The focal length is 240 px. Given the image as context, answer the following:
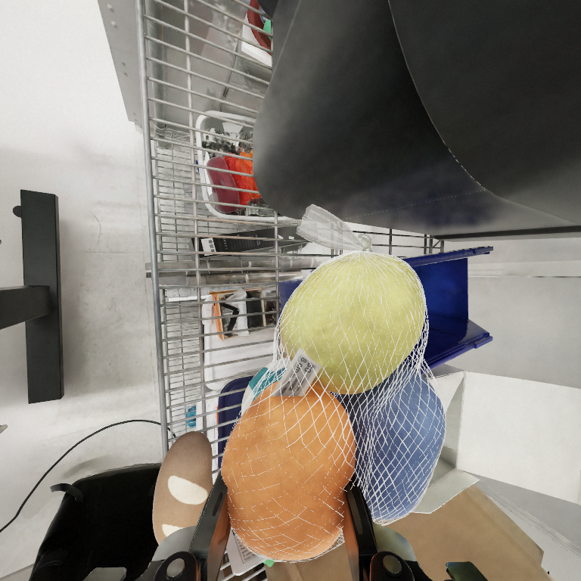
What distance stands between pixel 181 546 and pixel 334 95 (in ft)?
0.701

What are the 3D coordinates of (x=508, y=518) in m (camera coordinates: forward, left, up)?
(0.370, -0.344, -0.359)

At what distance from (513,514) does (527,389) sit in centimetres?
106.3

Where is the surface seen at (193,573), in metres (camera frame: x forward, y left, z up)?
(0.069, 0.029, -0.083)

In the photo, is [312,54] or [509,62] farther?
[312,54]

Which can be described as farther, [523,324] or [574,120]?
[523,324]

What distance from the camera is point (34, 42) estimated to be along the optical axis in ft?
2.333

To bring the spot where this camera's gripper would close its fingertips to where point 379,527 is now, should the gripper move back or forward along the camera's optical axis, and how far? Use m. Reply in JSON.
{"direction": "back", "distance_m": 0.031}

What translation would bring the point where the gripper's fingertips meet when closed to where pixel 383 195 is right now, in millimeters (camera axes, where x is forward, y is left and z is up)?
(76, -78, 174)

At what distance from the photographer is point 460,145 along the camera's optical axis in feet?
0.244

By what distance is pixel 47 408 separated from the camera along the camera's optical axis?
0.776 metres

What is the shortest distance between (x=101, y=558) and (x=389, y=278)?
1.046 metres

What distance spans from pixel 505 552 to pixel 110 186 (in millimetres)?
1280

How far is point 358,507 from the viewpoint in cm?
9.2

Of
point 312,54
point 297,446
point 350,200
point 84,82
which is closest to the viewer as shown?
point 297,446

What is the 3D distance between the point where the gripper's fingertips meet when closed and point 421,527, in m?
0.399

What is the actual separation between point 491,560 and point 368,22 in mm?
590

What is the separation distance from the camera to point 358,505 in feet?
0.305

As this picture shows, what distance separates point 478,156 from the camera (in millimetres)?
75

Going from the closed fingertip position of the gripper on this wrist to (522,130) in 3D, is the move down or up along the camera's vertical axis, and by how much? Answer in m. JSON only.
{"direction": "up", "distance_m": 0.141}

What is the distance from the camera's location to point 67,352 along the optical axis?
79.1 cm

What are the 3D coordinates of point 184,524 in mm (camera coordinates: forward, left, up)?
(242, 110, -241)

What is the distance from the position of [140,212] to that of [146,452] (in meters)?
0.916

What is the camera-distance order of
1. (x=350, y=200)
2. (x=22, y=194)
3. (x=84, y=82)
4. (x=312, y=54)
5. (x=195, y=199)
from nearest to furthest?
(x=312, y=54)
(x=350, y=200)
(x=195, y=199)
(x=22, y=194)
(x=84, y=82)

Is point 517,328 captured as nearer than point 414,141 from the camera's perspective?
No

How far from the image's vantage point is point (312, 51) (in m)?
0.147

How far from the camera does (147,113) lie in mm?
243
